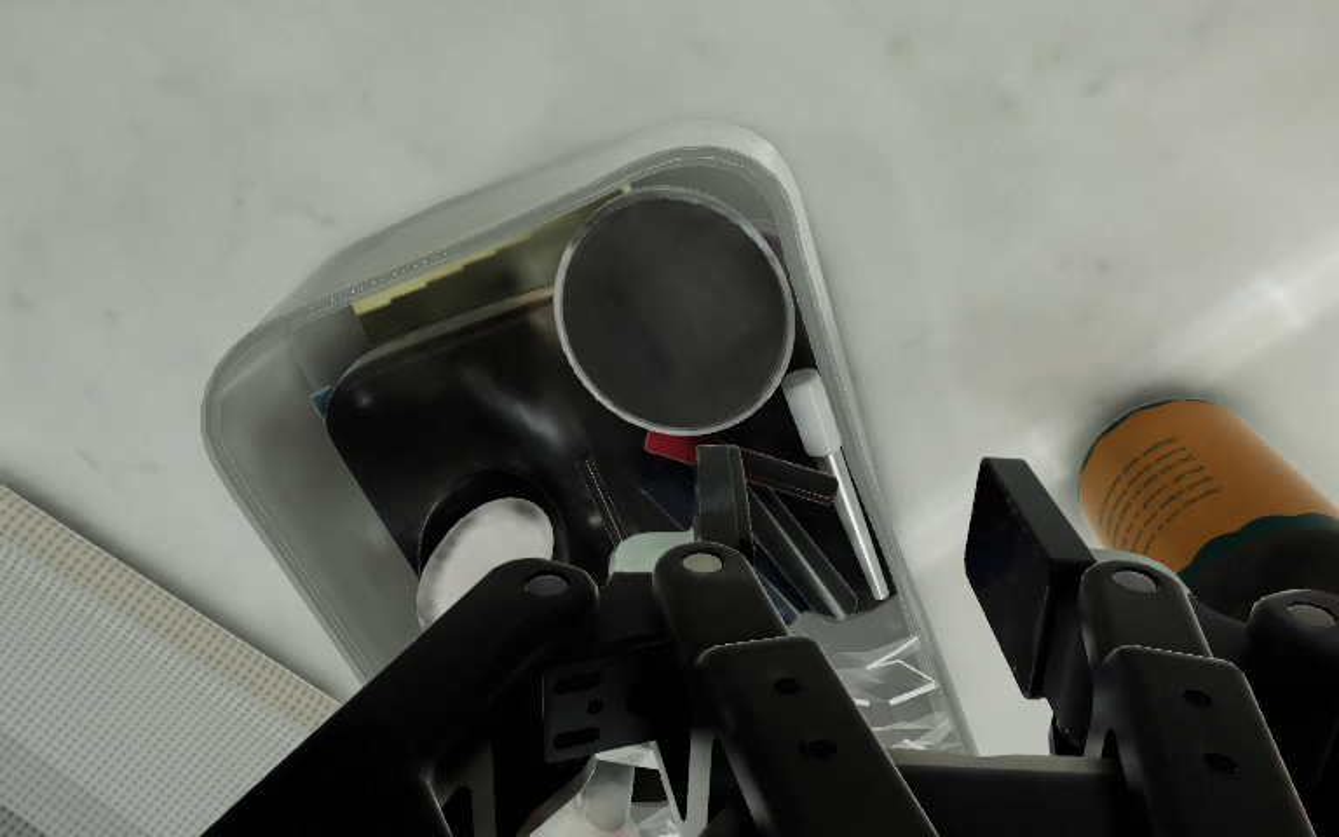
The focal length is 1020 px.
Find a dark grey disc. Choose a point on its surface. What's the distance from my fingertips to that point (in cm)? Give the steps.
Where the fingertips would meet: pixel (852, 500), depth ≈ 17.2 cm
Dark grey disc: pixel (698, 299), depth ≈ 23.3 cm
Ahead = object depth - fingertip depth = 23.3 - 17.2 = 6.1 cm
Right of the fingertips ≈ -2.4 cm
Down from the fingertips ≈ -4.1 cm
Total distance = sqrt(ahead^2 + right^2 + down^2) = sqrt(6.1^2 + (-2.4)^2 + (-4.1)^2) = 7.7 cm
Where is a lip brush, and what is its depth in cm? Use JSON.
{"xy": [806, 387], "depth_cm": 24.8}
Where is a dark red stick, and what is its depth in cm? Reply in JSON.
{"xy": [778, 476], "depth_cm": 25.1}
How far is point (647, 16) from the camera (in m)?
0.236
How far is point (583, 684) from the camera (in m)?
0.118
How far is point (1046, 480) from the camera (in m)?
0.284
